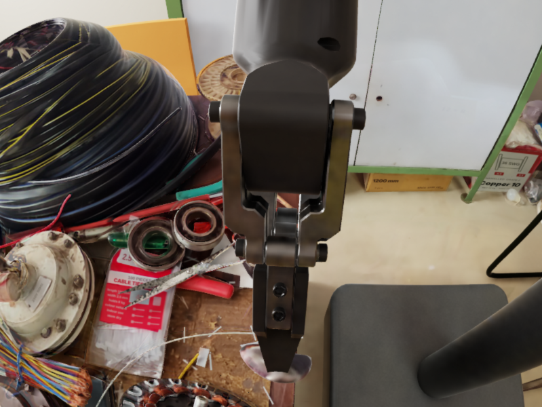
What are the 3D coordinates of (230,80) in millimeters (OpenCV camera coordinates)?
(-61, -179, 481)

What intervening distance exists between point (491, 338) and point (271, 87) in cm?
59.0

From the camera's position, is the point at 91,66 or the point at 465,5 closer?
the point at 91,66

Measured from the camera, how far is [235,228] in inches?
4.27

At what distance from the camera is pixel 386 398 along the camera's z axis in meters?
0.747

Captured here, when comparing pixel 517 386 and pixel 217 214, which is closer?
pixel 217 214

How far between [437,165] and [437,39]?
0.563 metres

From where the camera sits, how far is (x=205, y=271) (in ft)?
1.261

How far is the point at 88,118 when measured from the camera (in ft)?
1.236

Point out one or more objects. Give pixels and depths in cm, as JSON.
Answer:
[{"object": "cream fan motor", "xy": [51, 285], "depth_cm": 31.5}]

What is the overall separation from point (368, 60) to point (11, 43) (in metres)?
0.891

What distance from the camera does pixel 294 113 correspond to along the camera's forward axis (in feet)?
0.286

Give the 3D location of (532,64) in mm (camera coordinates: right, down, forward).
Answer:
(861, -472, 847)

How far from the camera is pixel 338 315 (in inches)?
35.23

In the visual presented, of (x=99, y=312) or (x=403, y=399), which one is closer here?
(x=99, y=312)

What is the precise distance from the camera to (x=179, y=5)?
0.803 m

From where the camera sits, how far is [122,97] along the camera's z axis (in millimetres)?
412

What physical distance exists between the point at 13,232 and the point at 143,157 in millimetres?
235
